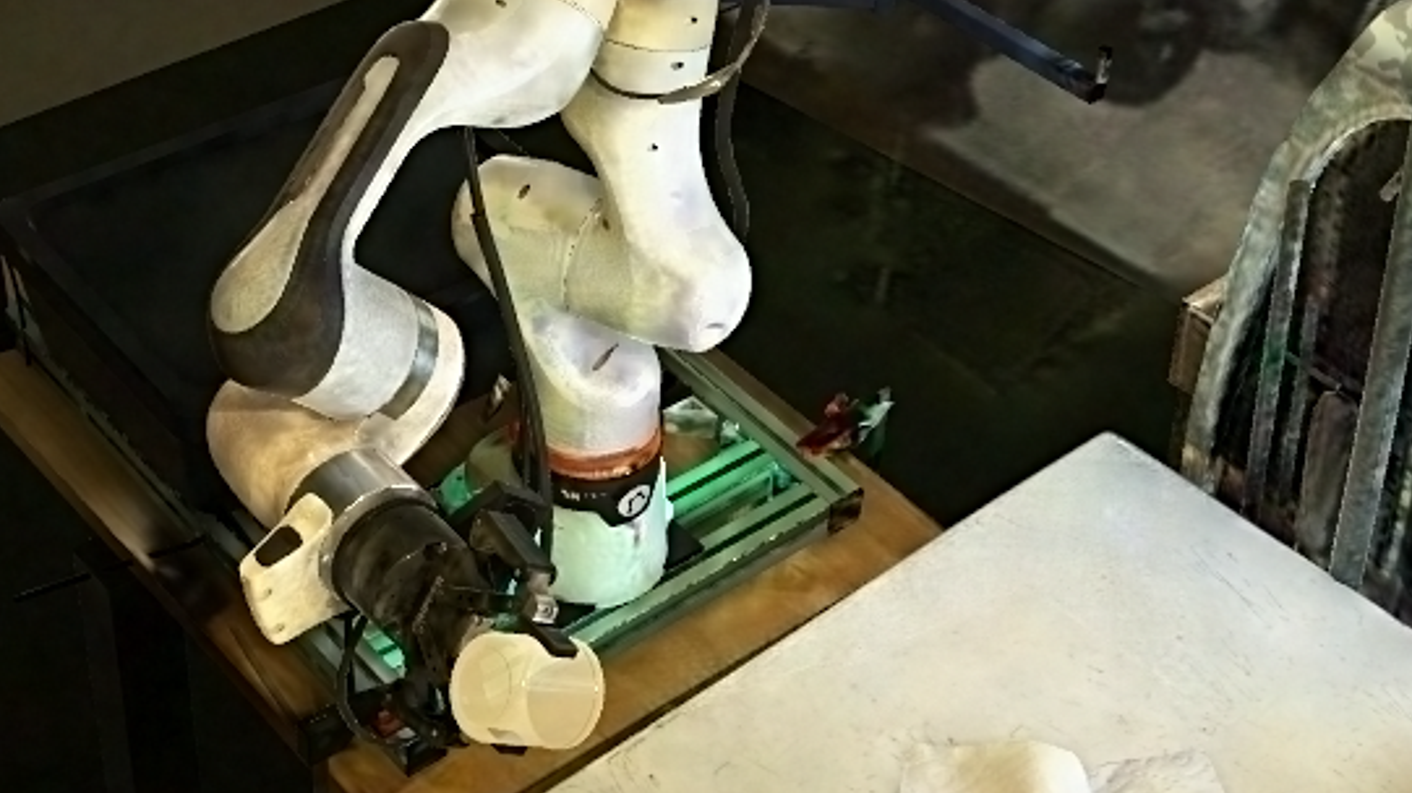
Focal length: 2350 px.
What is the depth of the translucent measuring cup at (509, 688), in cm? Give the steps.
True size ≈ 8.9 cm
Endpoints: (448, 684), (602, 695)
Apparent size = √((602 − 448)² + (695 − 684)²) = 154 px
Depth = focal length × true size / apparent size = 2350 × 8.9 / 154 = 135.8 cm
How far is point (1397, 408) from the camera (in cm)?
184.3
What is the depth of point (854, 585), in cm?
214.3
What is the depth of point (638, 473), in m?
1.975
